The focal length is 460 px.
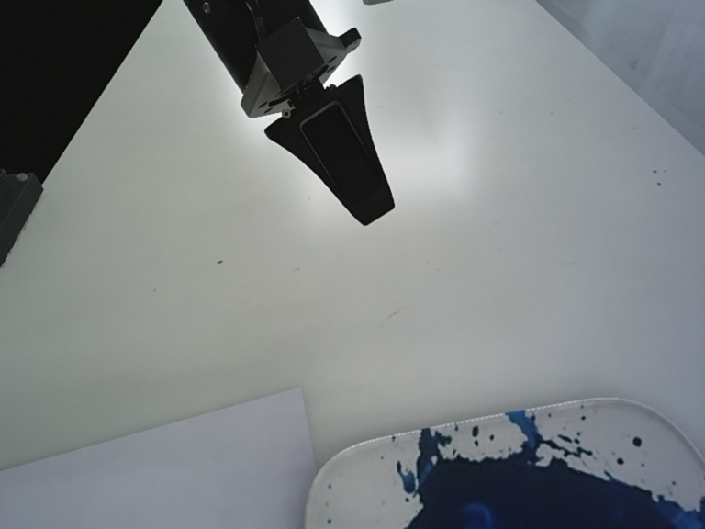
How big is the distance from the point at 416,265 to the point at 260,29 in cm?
25.0

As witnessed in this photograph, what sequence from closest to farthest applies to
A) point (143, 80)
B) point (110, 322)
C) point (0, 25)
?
point (110, 322)
point (143, 80)
point (0, 25)

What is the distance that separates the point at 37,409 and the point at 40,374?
0.030 meters

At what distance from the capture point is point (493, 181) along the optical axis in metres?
0.494

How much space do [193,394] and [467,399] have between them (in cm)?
19.8

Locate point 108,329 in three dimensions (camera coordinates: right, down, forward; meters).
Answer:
(-0.200, 0.053, 0.374)

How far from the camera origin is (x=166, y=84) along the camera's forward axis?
0.681 metres

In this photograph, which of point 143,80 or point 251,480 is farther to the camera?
point 143,80

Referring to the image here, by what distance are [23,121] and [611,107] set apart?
5.340ft

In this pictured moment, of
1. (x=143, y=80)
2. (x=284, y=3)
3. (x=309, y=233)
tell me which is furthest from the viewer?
(x=143, y=80)

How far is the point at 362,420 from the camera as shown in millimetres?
314

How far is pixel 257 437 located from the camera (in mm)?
306

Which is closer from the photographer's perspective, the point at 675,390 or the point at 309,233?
the point at 675,390

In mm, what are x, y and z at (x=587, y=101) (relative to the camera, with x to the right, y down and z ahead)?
(314, -217, 608)

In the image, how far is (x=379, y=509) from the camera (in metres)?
0.259

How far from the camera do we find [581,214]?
0.453 metres

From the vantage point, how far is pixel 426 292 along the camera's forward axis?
15.38 inches

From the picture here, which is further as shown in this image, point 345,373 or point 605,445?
point 345,373

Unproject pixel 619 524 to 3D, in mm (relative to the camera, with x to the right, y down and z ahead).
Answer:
(150, 146, 256)

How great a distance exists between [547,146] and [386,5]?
53.8 cm

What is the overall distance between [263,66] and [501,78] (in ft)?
1.873

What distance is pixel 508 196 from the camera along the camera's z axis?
1.560 feet

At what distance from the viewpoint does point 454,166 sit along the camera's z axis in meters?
0.515
